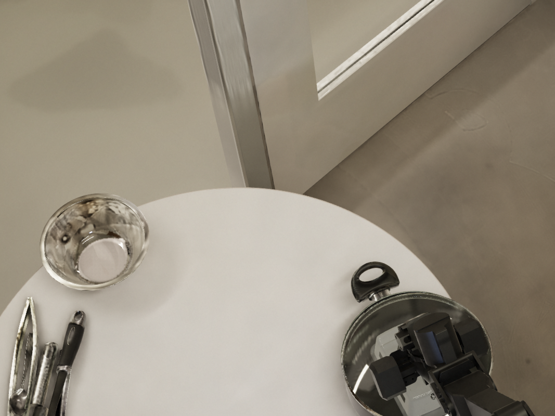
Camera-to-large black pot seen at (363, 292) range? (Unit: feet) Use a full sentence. From the lens, the large black pot seen at (363, 292) is about 7.6 feet away.
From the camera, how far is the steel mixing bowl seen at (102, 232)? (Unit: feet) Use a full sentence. The camera sees the steel mixing bowl seen at (102, 232) at a depth of 8.4 feet.
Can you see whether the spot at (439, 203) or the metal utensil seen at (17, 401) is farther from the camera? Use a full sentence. When the spot at (439, 203) and the metal utensil seen at (17, 401) are compared by camera distance, the farther is the spot at (439, 203).
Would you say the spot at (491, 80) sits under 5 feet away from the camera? No
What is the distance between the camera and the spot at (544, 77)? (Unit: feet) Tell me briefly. The scene depth at the spot at (544, 77) is 11.5 feet.
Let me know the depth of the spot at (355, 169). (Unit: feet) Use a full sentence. From where the picture was taken, the spot at (355, 169) is about 11.2 feet away.
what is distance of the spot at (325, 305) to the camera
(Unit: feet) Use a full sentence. Measured from the camera, the spot at (325, 305) is 8.0 feet away.
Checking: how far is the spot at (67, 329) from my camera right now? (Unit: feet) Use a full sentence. From where the picture was taken, the spot at (67, 329) is about 8.0 feet away.
